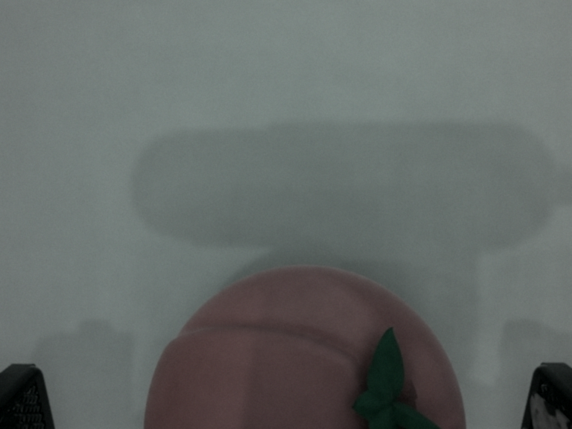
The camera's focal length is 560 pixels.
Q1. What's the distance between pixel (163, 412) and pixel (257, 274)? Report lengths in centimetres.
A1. Roughly 3.1 cm.

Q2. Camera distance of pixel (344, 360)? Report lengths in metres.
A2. That's 0.090 m.

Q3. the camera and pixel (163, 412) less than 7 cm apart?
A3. No.

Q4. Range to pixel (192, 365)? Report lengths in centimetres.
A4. Maybe 9.5 cm.

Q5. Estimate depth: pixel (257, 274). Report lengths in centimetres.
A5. Roughly 11.1 cm from the viewpoint.

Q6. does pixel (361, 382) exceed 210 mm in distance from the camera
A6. No.

